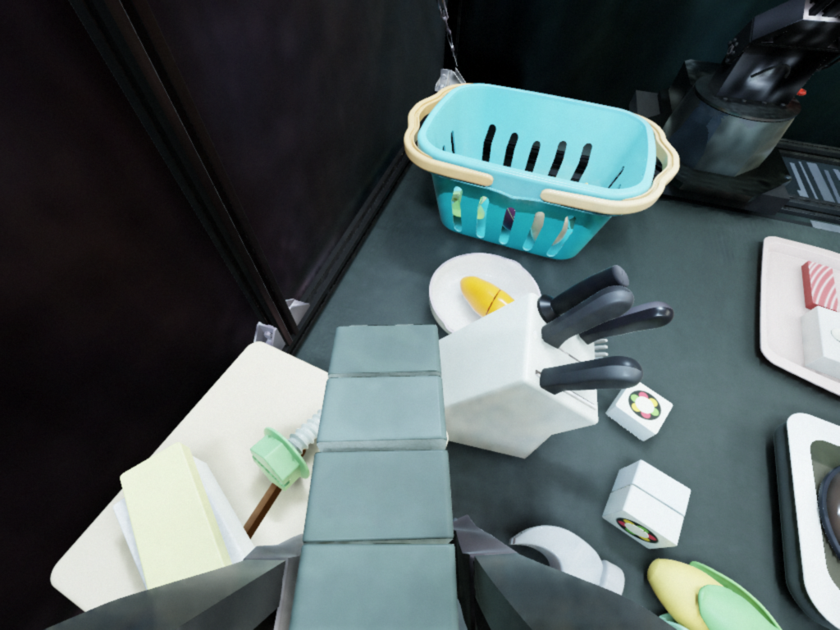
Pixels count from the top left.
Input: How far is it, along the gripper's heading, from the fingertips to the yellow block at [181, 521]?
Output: 4.0 cm more.
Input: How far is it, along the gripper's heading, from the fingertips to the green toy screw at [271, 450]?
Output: 5.9 cm more.
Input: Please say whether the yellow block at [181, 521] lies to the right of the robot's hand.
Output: nope
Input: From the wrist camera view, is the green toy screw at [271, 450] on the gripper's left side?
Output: yep
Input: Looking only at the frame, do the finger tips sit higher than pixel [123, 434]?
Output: Nope.
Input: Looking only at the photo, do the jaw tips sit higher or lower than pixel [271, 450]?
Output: In the photo, the jaw tips appear lower than pixel [271, 450].
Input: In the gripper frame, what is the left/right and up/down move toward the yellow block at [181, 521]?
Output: Go 9.4 cm left and 2.0 cm down.
